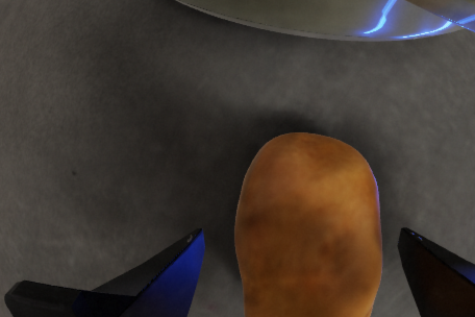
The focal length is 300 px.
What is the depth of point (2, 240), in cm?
14.9
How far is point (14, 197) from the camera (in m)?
0.14
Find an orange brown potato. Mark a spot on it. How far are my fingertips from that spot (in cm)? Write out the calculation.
Where the fingertips would meet: at (303, 241), depth ≈ 13.0 cm
Orange brown potato: at (304, 291), depth ≈ 9.1 cm
Ahead = object depth − fingertip depth = 9.1 − 13.0 = -3.9 cm
Right of the fingertips ≈ -0.3 cm
Down from the fingertips ≈ 1.1 cm
Distance = √(ahead² + right² + down²) = √((-3.9)² + (-0.3)² + 1.1²) = 4.1 cm
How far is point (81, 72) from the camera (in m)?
0.13
